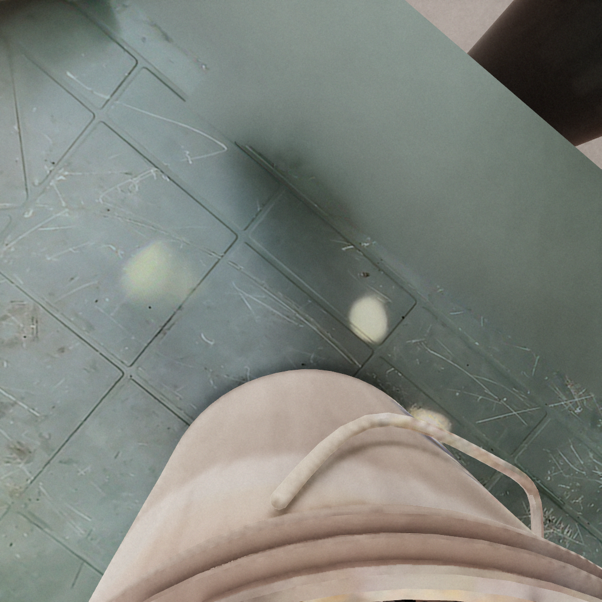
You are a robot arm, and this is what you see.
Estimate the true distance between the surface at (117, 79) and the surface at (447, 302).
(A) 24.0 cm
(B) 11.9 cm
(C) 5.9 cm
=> A
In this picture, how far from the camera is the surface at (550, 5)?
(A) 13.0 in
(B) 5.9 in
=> A
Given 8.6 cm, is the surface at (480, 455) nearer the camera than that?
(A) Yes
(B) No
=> B
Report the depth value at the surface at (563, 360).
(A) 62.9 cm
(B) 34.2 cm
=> B
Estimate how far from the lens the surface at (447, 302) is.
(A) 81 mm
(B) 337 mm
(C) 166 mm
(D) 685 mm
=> B
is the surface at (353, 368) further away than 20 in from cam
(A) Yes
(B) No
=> B
